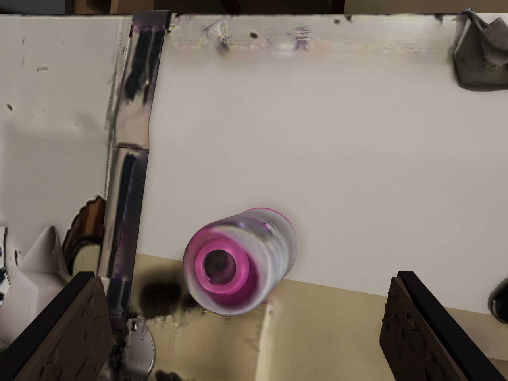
| the dark grey scraps at (483,40) distance to camera | 22.6 cm |
| the spot at pixel (204,290) fingertip range | 7.6 cm |
| pre-approach gripper alignment for the dark grey scraps at (483,40) | right: 16.5 cm, up: 8.1 cm |
| tool-frame planar fingertip move to the spot at pixel (142,339) | left: 9.9 cm, down: 16.8 cm |
| sideways move to the spot at pixel (507,79) | right: 18.9 cm |
